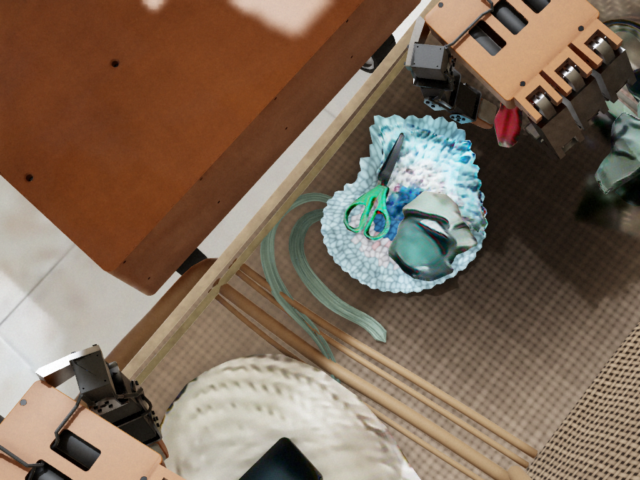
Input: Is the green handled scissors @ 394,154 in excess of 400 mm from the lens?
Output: yes
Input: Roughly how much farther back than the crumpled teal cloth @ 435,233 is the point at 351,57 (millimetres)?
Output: about 160 mm
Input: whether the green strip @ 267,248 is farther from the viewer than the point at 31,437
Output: yes
